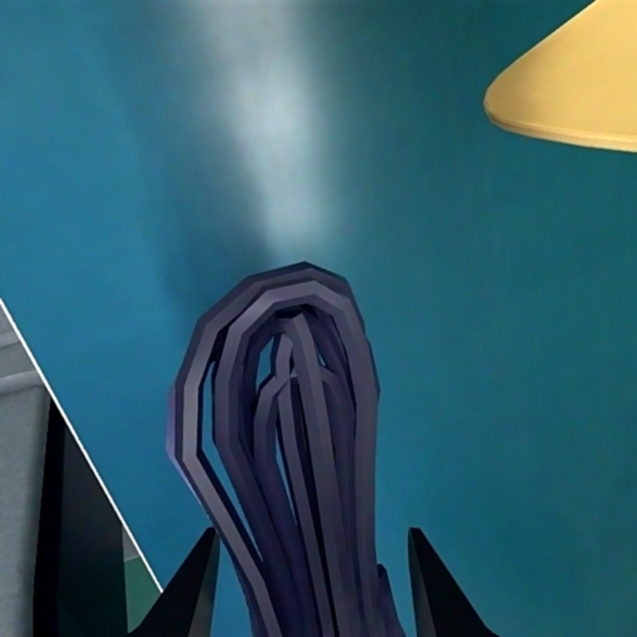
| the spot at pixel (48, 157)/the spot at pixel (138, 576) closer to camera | The spot at pixel (48, 157). |
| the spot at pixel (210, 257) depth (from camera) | 23 cm. |
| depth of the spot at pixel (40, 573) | 51 cm. |
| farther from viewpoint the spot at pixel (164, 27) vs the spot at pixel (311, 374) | The spot at pixel (164, 27). |
